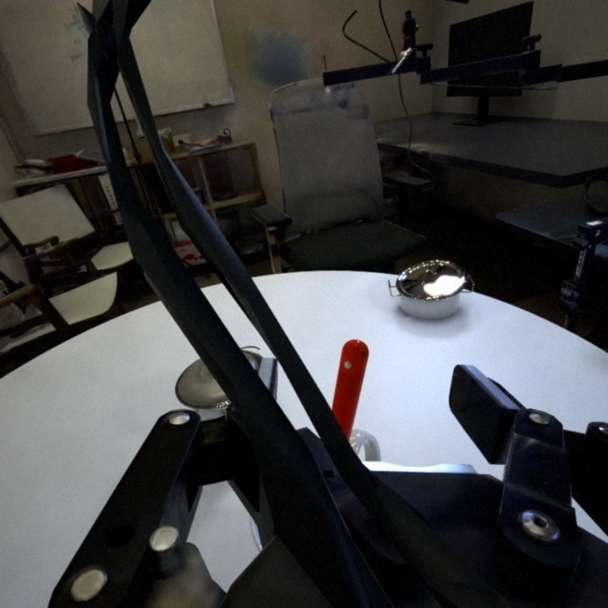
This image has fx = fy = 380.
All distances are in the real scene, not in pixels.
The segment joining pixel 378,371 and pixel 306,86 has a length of fifty-one inches.
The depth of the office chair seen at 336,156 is fifty-eight inches.
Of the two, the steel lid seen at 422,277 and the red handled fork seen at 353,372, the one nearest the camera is the red handled fork.
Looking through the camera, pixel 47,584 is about thirteen inches away.
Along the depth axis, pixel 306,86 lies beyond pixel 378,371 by thirty-six inches.
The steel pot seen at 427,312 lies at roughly twenty-two inches from the camera.
